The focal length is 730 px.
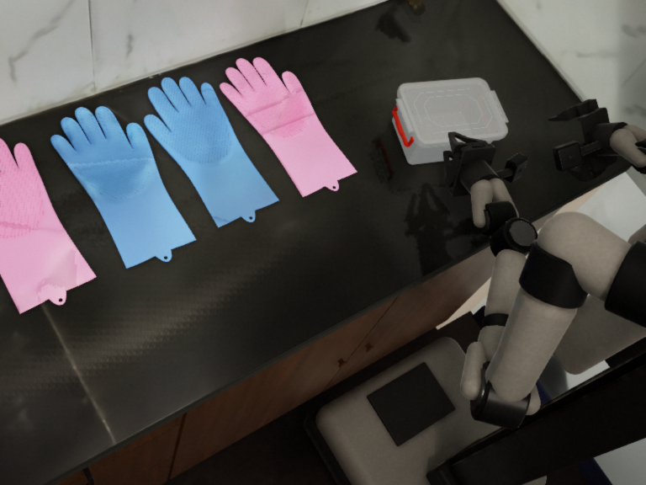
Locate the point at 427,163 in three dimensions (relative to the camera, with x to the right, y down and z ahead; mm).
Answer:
(209, -157, 1455)

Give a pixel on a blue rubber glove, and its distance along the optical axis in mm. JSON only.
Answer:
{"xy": [136, 217], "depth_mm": 1251}

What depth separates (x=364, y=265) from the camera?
131.4cm

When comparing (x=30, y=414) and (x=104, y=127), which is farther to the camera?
(x=104, y=127)

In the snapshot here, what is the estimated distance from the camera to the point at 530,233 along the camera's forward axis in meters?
1.206

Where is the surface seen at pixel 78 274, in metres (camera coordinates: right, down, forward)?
(-0.396, 0.051, 1.181)

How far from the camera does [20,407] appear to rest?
3.514 ft

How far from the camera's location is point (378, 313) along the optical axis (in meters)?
1.478

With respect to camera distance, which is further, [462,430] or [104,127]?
[462,430]

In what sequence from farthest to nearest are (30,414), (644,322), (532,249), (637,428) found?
1. (637,428)
2. (30,414)
3. (532,249)
4. (644,322)

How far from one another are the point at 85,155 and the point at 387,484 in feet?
3.567

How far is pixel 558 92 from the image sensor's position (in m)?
1.634

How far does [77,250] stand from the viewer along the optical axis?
1.200 meters

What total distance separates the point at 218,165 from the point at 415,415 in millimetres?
927

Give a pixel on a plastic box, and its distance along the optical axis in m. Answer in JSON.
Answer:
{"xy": [410, 154], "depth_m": 1.420}

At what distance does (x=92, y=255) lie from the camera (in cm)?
120.5

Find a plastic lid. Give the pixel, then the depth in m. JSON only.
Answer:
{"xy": [425, 112], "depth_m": 1.391}

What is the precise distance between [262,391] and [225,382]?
355 mm

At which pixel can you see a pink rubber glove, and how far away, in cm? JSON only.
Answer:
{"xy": [309, 146], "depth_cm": 140.4}

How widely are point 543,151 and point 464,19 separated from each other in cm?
37.2

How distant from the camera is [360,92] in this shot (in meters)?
1.501
